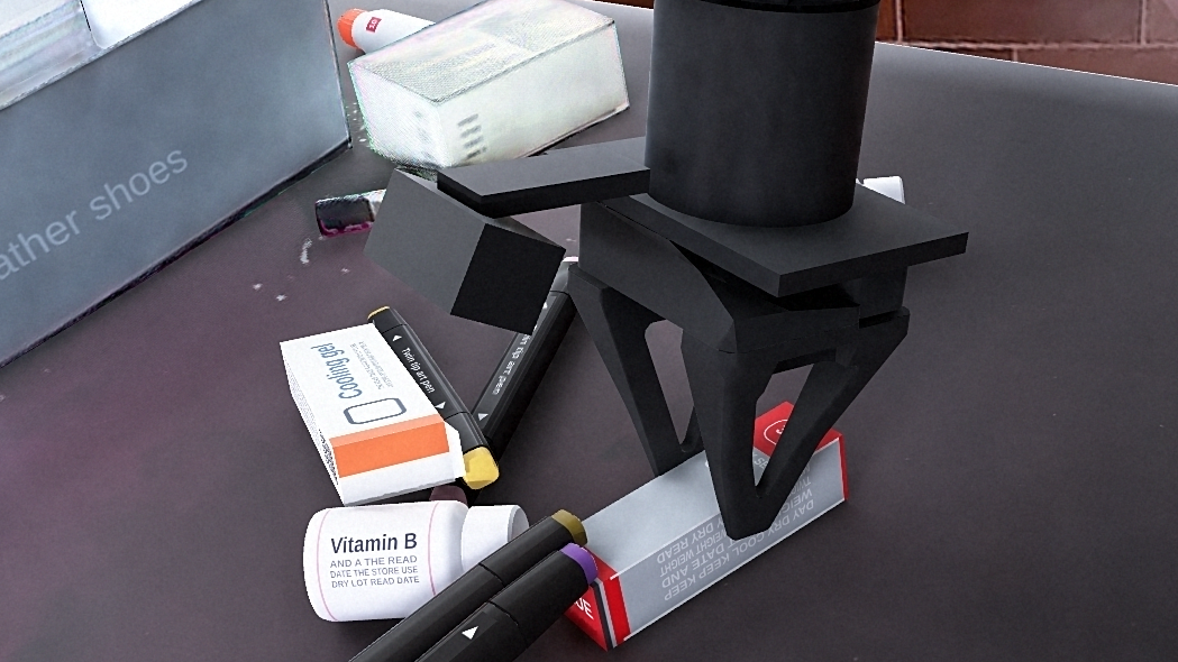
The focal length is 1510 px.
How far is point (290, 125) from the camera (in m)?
0.685
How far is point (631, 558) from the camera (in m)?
0.426
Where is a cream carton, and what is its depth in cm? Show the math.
Position in the image: (422, 101)
Opposite edges: (369, 142), (615, 30)
Apparent size = √((615 - 369)² + (142 - 30)²) = 270 px
Physical size ≈ 12.7 cm
Depth = focal length · physical size / apparent size = 1510 · 12.7 / 270 = 71.0 cm
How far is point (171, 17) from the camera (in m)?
0.602
